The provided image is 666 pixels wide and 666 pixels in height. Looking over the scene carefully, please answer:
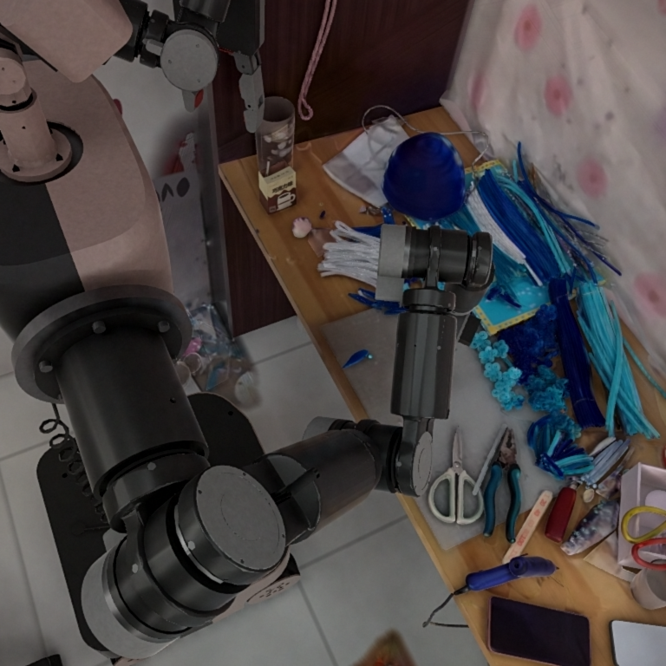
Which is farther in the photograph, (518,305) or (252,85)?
(518,305)

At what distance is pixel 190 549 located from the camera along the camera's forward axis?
483 mm

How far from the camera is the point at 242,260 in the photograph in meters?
1.76

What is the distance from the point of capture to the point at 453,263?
2.362 feet

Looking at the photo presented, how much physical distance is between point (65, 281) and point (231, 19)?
26.21 inches

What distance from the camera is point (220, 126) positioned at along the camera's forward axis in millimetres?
1367

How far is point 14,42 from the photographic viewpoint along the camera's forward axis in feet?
1.77

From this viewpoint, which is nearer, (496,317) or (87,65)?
(87,65)

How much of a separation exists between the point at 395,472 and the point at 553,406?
0.56 meters

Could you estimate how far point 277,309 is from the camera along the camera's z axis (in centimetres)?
202.9

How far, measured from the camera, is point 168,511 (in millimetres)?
512

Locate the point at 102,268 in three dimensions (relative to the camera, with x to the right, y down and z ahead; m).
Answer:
(-0.203, -0.057, 0.589)

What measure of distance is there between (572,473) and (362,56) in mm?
921

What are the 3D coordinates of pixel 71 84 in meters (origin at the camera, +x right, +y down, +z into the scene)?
(-0.271, -0.257, 0.692)

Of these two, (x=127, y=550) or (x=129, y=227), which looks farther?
(x=129, y=227)

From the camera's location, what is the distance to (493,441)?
1.14 metres

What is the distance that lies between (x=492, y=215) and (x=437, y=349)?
30.30 inches
